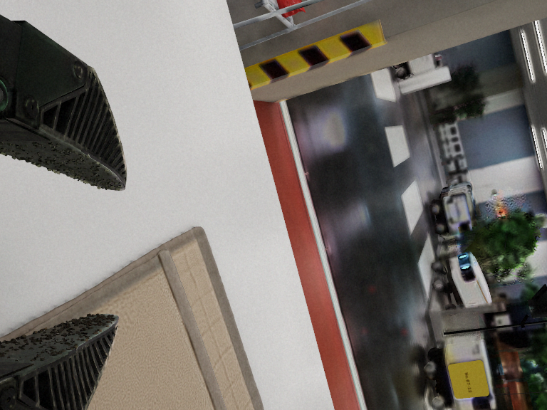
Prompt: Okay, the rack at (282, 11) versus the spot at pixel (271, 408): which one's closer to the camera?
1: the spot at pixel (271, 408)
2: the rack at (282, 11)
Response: 1

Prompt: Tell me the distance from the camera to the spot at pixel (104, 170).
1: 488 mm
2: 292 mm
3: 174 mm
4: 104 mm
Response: 3

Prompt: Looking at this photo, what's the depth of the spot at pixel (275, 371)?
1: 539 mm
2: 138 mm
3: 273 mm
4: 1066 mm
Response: 1

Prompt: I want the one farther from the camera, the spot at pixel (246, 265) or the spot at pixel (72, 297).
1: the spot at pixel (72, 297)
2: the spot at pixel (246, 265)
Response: 2

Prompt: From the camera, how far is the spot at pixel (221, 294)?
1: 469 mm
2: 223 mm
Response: 1

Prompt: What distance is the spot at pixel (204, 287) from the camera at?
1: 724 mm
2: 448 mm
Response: 2

